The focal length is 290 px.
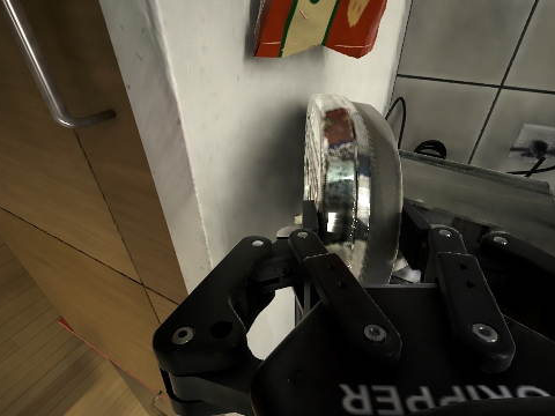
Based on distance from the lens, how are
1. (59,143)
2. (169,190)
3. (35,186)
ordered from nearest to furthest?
(169,190) → (59,143) → (35,186)

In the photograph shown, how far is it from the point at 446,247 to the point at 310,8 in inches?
6.10

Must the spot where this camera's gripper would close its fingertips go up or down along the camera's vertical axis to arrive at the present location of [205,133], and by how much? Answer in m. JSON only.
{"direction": "up", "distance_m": 0.046}

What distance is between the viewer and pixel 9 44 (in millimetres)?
265

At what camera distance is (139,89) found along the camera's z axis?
15.4 centimetres

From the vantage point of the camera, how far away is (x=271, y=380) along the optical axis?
0.219 ft

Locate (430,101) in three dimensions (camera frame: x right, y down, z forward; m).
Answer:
(0.340, -0.236, 0.635)

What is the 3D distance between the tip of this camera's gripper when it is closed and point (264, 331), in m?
0.244

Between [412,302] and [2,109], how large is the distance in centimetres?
45.5

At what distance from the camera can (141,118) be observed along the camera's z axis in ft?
0.541

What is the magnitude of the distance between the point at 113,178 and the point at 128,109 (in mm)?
98

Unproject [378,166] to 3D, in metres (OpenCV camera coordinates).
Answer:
(0.052, -0.021, 0.148)

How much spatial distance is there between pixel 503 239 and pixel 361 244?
0.056m

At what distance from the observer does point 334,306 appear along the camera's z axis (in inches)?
3.08

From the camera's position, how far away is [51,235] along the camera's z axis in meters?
0.520

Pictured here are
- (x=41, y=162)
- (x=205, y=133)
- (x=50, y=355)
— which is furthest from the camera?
(x=50, y=355)

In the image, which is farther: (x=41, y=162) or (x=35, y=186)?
(x=35, y=186)

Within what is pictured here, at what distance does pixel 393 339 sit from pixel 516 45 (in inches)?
27.30

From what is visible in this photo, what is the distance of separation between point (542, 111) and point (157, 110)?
2.330 ft

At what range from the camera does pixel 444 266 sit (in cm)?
9.0

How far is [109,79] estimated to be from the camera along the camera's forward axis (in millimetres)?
223

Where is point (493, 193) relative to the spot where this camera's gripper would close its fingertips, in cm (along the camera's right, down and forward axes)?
(27.8, -2.5, 25.7)

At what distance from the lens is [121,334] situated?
660 mm

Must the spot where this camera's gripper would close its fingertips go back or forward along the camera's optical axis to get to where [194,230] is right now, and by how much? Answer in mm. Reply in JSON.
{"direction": "forward", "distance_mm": 32}

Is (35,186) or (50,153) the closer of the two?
(50,153)

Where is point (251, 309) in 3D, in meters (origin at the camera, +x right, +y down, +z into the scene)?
(-0.010, 0.040, 0.115)

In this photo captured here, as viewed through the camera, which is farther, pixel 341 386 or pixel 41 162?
pixel 41 162
